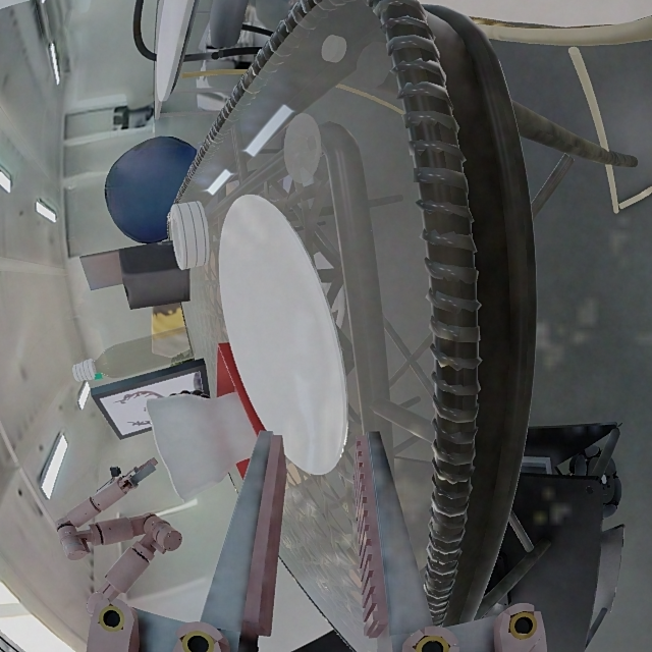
the white cup L/R of the fingertips:
Left.
Vertical TCP aim correction toward the white tape roll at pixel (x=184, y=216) (wrist cam):
Up.
the dark grey open box at pixel (x=158, y=280) distance (gripper tips):
41 cm.
the white plate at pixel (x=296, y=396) z distance from camera:
18 cm.
required vertical gripper shift to the surface at (x=257, y=198), wrist frame:
7 cm up.
